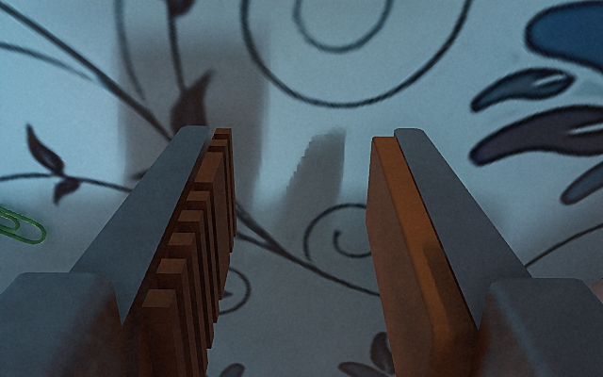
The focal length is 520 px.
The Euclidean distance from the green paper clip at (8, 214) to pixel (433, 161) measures 4 inches.
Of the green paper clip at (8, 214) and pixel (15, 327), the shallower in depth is pixel (15, 327).
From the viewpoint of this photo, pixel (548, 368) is 1 inch away.
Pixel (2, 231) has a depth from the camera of 5 inches.
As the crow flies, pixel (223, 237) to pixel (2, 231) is 4 inches.
